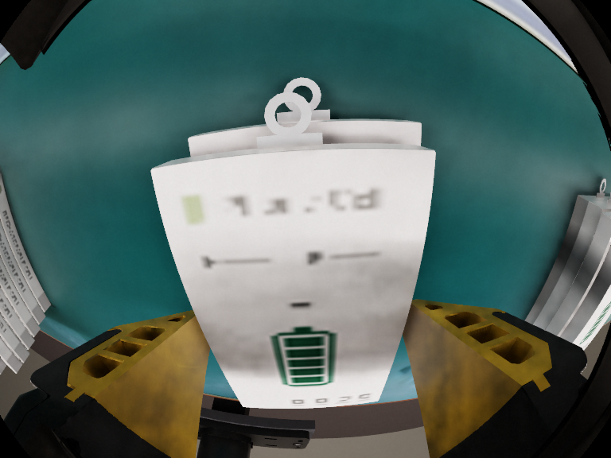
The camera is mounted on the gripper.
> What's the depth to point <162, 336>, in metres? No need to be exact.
~0.06 metres
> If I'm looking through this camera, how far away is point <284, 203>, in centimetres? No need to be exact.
~6 centimetres
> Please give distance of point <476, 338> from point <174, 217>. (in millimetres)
~95 millimetres
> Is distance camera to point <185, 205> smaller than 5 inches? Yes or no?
yes
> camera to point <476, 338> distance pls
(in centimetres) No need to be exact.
~6 centimetres
